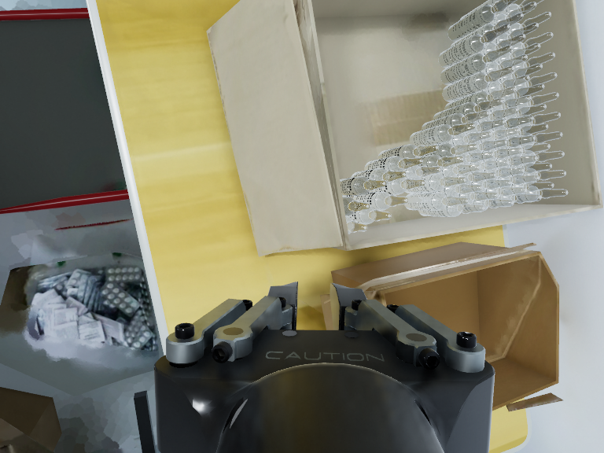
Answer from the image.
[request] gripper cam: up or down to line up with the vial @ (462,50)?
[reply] up
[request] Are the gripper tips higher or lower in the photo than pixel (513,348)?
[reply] higher
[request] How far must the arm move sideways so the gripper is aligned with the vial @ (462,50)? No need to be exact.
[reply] right: 0.15m
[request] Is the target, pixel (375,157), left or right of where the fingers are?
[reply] right
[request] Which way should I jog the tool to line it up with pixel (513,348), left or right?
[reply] right
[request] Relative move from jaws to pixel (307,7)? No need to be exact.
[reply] left: 0.00m, up: 0.18m and forward: 0.11m
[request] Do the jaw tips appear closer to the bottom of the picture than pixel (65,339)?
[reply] no
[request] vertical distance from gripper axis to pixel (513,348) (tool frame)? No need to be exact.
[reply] down: 0.12m
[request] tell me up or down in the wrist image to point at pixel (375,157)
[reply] up
